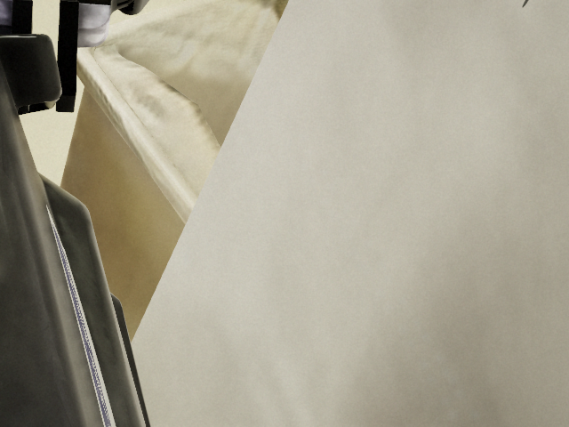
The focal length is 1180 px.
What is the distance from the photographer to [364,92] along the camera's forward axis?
827 millimetres

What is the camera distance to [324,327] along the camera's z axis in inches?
36.76

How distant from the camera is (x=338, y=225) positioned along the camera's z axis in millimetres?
888

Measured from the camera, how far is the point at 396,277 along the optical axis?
0.831 meters

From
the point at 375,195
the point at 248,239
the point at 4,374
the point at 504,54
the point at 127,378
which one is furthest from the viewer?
the point at 248,239

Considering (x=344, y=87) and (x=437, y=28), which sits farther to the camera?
(x=344, y=87)

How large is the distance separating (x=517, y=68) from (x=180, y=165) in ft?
2.526

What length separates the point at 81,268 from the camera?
410 mm

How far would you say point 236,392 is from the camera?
110.1cm

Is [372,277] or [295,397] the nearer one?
[372,277]

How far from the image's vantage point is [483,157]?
2.377 feet

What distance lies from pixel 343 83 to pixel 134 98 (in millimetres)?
638

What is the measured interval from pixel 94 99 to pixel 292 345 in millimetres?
570

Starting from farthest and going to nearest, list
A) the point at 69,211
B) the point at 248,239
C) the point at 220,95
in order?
the point at 220,95 → the point at 248,239 → the point at 69,211

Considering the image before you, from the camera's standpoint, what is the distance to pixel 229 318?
108.5 cm

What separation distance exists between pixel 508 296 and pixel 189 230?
18.38 inches

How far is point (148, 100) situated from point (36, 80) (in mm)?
1061

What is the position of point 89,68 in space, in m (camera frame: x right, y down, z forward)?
(-0.238, -0.176, 1.433)

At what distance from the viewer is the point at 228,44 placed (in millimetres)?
1665

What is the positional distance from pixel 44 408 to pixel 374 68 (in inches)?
21.56

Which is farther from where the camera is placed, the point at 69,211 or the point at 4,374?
the point at 69,211

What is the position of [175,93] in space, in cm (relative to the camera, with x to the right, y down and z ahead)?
(-13.7, -15.0, 148.0)

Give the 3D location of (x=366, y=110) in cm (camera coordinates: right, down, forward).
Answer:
(5.8, -7.2, 82.9)
